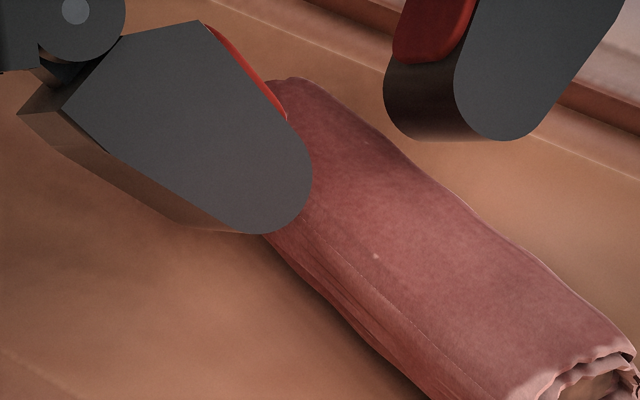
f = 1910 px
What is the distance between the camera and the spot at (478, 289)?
roughly 16.1 inches

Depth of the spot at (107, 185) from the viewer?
roughly 19.1 inches

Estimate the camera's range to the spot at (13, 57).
roughly 15.1 inches

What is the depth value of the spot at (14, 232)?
roughly 18.6 inches

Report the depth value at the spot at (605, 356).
roughly 15.5 inches

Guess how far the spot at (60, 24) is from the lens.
roughly 15.2 inches

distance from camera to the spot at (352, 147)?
roughly 17.8 inches

